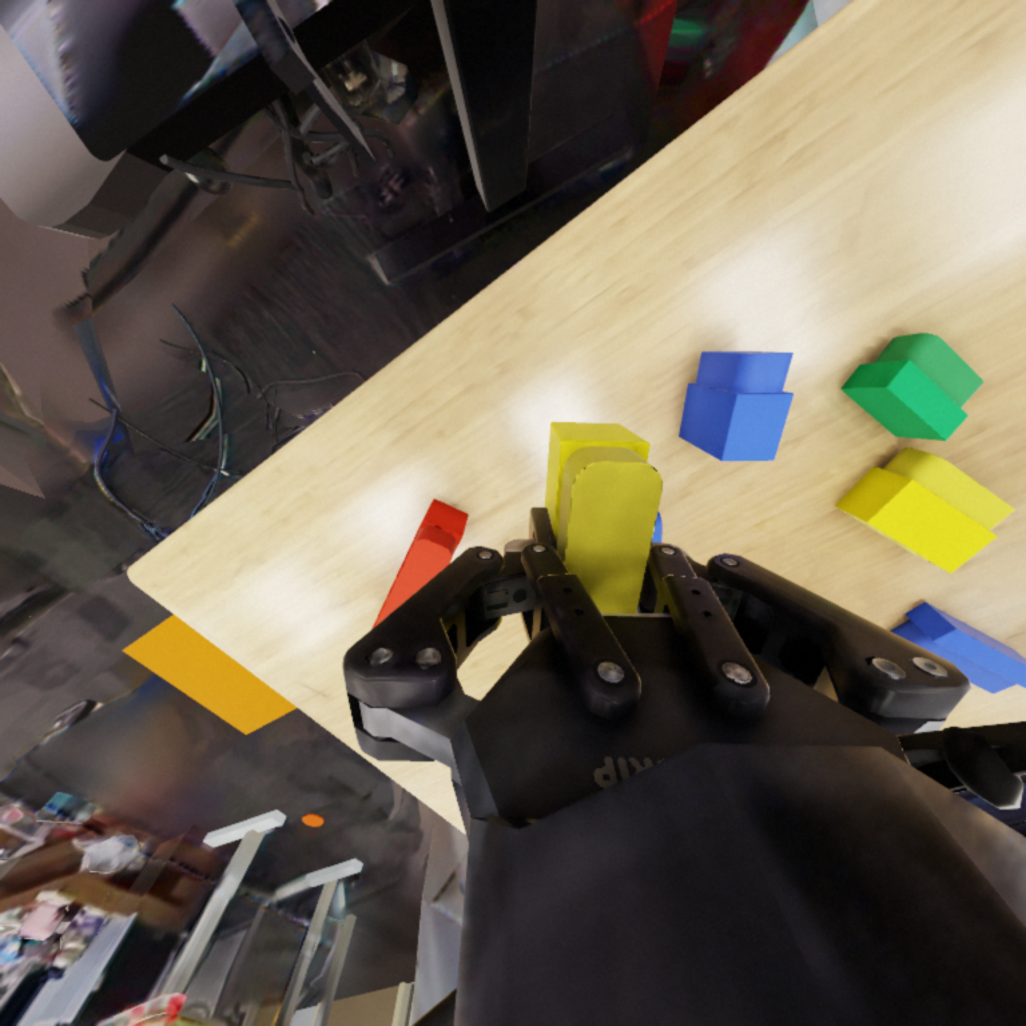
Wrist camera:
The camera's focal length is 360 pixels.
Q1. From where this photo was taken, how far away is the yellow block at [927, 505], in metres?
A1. 0.260 metres or so.

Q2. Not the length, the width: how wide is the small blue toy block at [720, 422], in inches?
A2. Around 2.6 inches, I'd say.

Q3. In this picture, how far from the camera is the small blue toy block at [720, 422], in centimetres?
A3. 21.5 centimetres.

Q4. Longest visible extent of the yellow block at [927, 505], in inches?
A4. Best guess, 4.0 inches.

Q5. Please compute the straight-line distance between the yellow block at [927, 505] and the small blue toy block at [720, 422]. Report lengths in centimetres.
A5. Looks like 18.6 centimetres.

